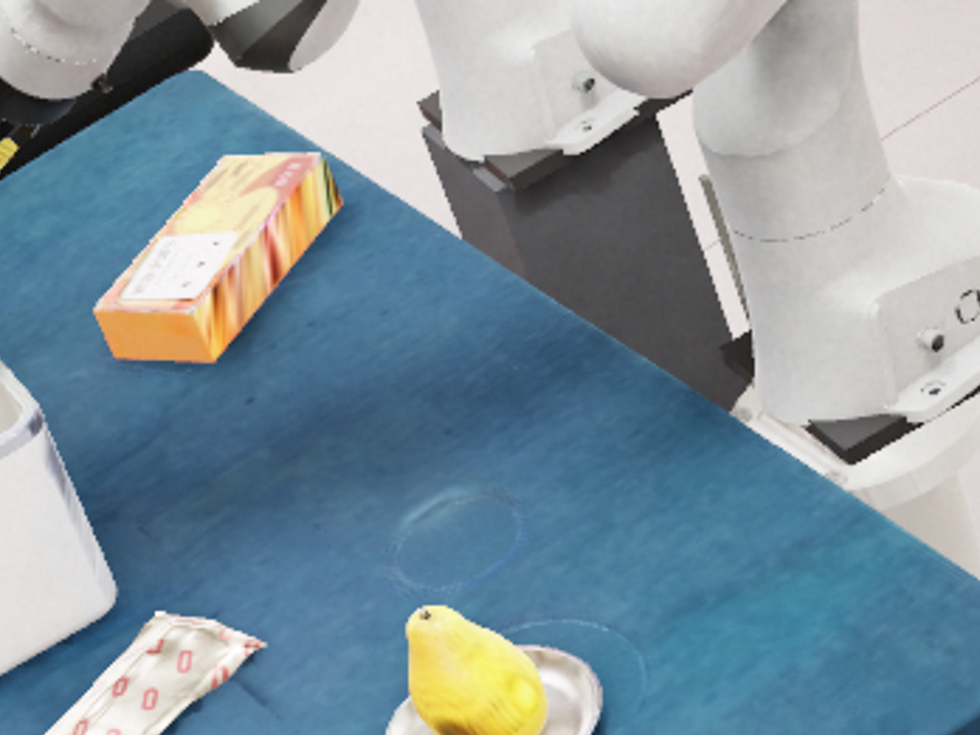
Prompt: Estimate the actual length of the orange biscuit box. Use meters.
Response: 0.22 metres

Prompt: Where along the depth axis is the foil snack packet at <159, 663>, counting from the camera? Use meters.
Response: 2.51 metres

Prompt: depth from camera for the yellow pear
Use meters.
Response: 2.29 metres

